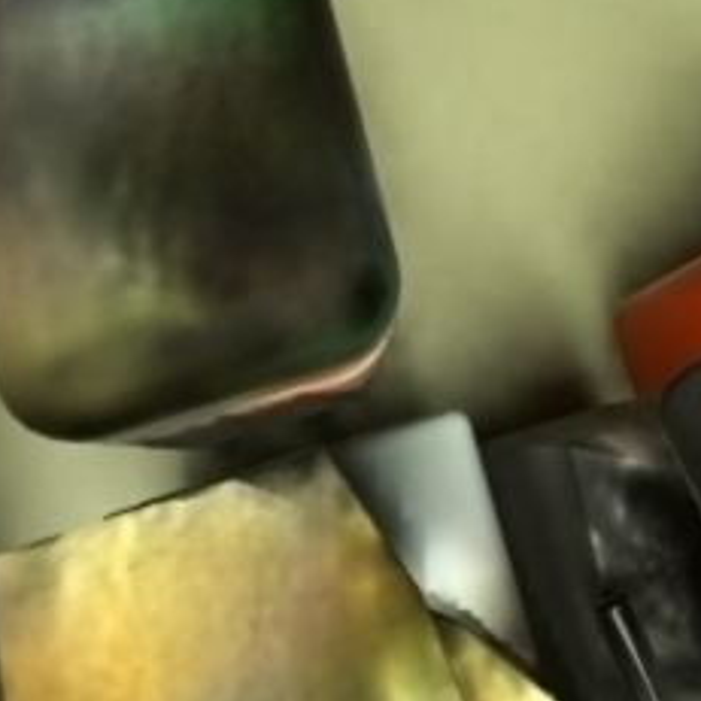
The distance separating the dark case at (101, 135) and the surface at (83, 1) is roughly 2.3 centimeters.
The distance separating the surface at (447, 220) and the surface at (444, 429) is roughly 11.5 centimeters.
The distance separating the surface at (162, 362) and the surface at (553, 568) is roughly 8.7 centimeters.
